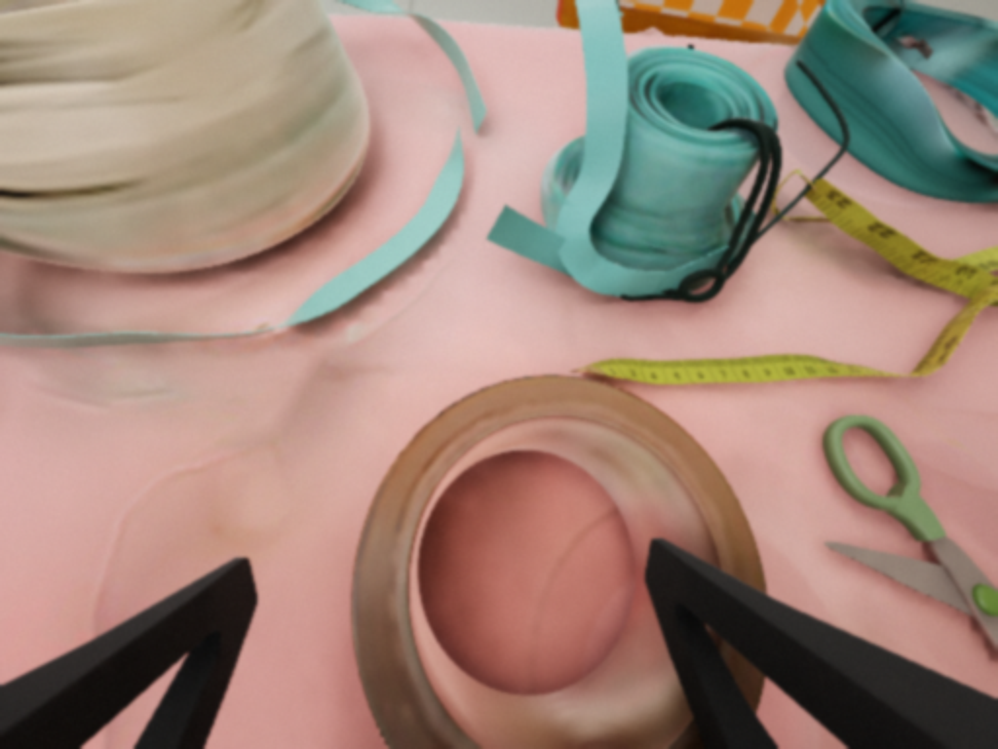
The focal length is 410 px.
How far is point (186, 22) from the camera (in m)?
0.13
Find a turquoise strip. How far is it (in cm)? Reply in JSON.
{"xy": [599, 110], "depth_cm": 15.8}
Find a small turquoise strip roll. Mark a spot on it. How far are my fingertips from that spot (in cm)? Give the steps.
Where the fingertips would meet: pixel (459, 567), depth: about 10.3 cm
Small turquoise strip roll: pixel (689, 194), depth: about 17.0 cm
Forward = object depth - fingertip depth = 17.0 - 10.3 = 6.7 cm
Right of the fingertips: about 8.9 cm
Down from the fingertips: about -12.4 cm
Straight-line distance = sqrt(forward^2 + right^2 + down^2) = sqrt(6.7^2 + 8.9^2 + (-12.4)^2) = 16.7 cm
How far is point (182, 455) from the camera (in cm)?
14.9
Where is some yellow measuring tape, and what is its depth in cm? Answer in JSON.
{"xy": [776, 367], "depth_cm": 18.3}
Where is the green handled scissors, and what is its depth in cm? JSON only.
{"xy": [959, 584], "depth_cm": 14.8}
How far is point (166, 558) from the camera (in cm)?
13.5
